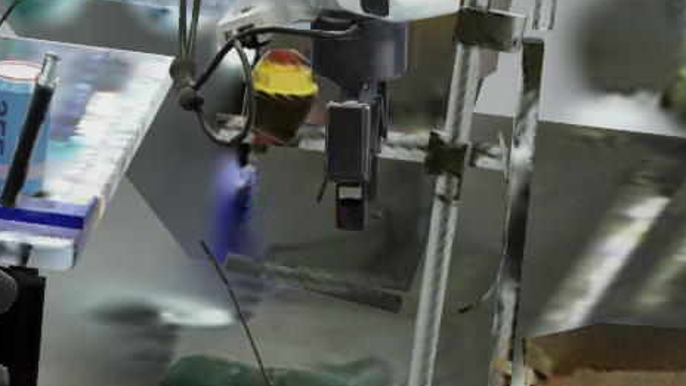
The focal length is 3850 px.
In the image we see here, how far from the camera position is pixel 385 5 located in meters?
2.905

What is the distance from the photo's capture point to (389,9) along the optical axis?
290.4cm

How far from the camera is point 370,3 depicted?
2920mm

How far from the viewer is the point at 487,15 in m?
4.815

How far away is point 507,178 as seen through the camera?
15.999 feet
